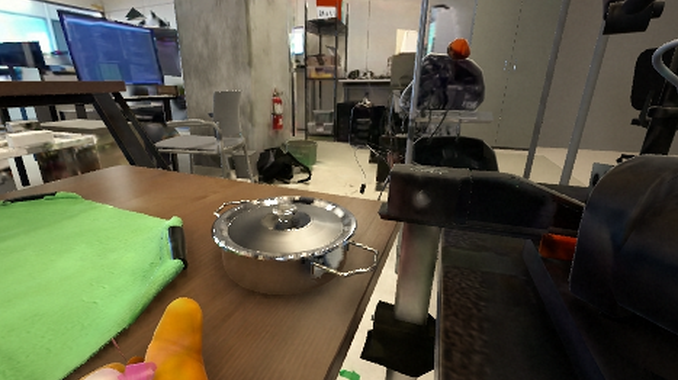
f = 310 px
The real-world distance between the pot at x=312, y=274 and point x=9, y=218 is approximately thirty-one centimetres.
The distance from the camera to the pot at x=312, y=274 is nineteen centimetres.
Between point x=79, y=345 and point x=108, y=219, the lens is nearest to point x=79, y=345.
